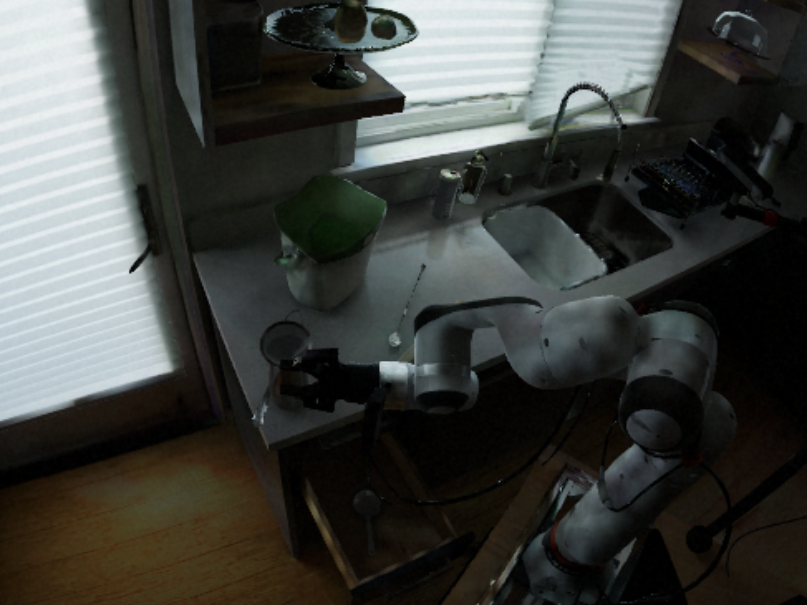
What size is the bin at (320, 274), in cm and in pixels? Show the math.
True size ≈ 32.1 cm
Opposite edges: (299, 301), (341, 177)
Apparent size = sqrt((341 - 299)^2 + (301 - 177)^2) = 131 px
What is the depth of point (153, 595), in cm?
152.4
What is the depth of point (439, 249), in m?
1.522
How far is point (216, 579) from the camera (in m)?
1.604
